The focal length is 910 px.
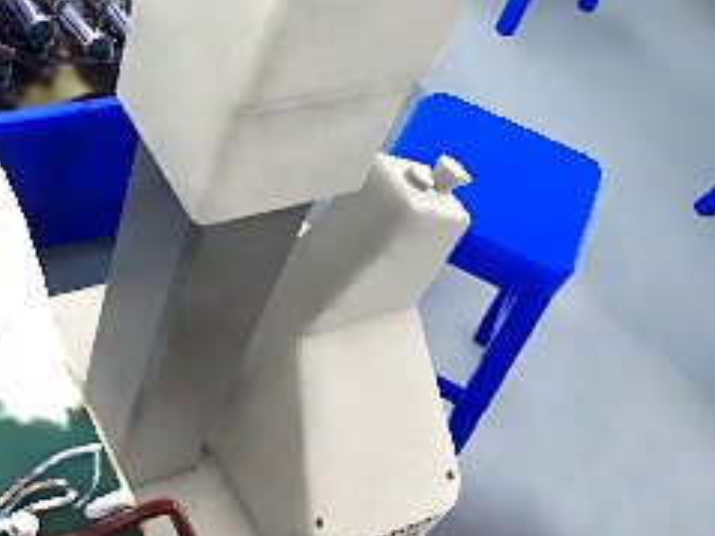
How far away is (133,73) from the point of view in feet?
2.33

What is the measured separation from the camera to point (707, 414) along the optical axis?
1.86 meters

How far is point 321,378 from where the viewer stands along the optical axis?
1.03 m

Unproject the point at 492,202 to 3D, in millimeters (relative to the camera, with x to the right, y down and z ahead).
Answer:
(161, -88, 1322)

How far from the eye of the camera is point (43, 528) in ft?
1.67

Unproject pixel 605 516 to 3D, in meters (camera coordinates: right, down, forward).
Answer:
(0.370, 0.402, 1.629)

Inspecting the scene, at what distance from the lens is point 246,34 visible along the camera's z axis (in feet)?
1.86

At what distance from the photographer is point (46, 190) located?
1438 mm

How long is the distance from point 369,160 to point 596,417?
114.8 centimetres

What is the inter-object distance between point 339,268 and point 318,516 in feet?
0.89

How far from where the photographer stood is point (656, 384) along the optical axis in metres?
1.87

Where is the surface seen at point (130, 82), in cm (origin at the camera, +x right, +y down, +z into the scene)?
(-18.6, -15.2, 71.8)

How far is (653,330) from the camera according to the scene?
1.96 m

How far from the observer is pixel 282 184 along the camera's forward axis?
0.70m
